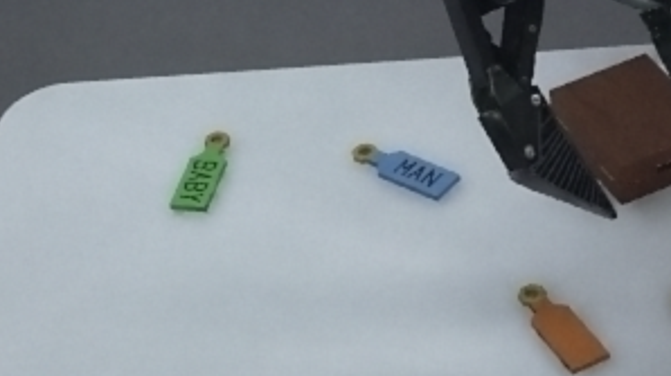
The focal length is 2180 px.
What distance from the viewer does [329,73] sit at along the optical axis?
1320 millimetres

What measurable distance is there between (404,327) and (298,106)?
20.5cm

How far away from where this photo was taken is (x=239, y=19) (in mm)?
2714

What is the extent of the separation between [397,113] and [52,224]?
211mm

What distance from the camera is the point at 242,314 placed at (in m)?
1.168

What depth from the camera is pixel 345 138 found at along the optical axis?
1270mm

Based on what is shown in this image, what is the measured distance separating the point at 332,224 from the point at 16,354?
0.189 m

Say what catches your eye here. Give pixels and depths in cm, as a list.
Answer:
- man tag (401, 174): 123.2 cm
- baby tag (201, 178): 125.2 cm
- orange tag (566, 323): 112.4 cm

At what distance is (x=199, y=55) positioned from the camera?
2.668 meters

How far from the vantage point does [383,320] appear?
114.9 cm

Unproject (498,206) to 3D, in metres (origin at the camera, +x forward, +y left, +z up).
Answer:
(1.207, -0.090, -0.010)

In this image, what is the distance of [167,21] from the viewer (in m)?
2.730

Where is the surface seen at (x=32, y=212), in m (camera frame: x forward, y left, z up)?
(1.256, 0.175, -0.014)

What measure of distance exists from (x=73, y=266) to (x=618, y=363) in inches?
12.30

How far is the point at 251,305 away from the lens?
46.14 inches
